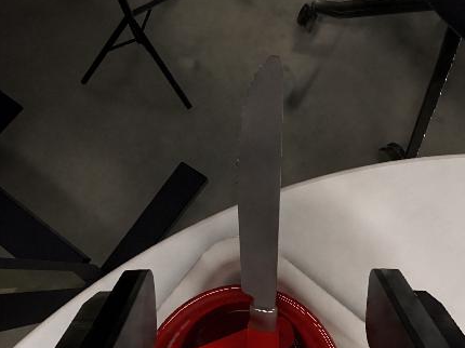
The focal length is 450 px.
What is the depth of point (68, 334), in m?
0.091
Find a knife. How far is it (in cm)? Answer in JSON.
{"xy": [256, 126], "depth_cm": 15.0}
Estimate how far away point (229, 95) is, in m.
1.094
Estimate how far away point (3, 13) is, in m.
1.149
